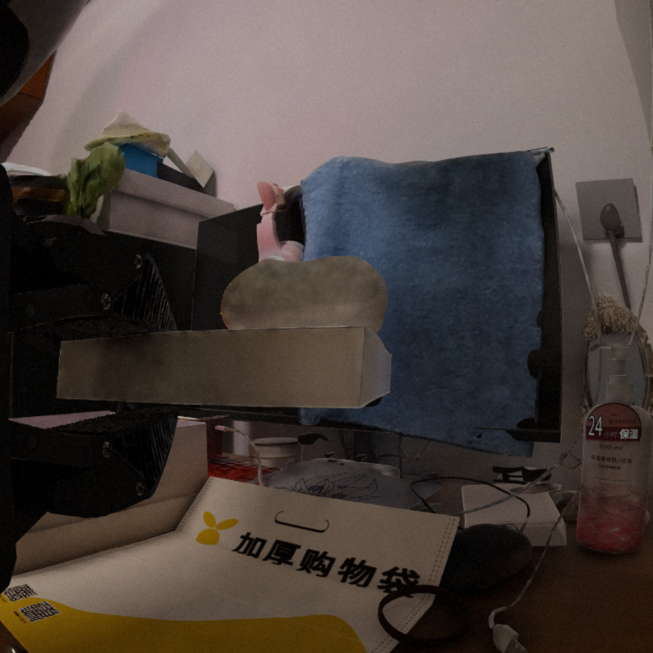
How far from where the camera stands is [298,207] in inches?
27.29

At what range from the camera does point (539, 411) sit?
483 millimetres

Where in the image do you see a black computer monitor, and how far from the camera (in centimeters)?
[552, 431], 47.0 centimeters

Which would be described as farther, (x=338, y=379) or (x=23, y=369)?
(x=23, y=369)

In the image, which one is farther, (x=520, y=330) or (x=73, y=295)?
(x=520, y=330)

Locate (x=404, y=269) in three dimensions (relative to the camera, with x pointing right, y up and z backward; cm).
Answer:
(9.2, 6.9, -56.2)

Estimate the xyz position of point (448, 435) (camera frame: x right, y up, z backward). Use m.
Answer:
(0.143, -0.125, -0.533)

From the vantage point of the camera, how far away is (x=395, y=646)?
235 millimetres

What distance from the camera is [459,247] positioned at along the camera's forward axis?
0.55 meters

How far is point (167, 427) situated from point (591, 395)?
0.52 metres

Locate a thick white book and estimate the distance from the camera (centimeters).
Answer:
[343, 380], 14.6 centimeters

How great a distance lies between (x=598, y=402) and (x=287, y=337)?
49.2 cm

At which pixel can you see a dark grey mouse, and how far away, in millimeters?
(484, 562), 305 millimeters

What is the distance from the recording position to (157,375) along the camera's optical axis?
0.16m

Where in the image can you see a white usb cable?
(507,643)

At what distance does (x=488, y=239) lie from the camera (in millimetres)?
532

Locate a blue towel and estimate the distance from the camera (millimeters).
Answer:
[460,355], 535 millimeters

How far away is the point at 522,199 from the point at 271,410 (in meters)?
0.44

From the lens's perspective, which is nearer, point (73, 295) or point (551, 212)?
point (73, 295)

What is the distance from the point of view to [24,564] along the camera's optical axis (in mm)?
295

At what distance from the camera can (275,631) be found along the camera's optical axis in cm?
25.0

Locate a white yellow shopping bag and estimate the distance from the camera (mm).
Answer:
[221,606], 280 mm

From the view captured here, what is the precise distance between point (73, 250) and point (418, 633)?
0.921ft
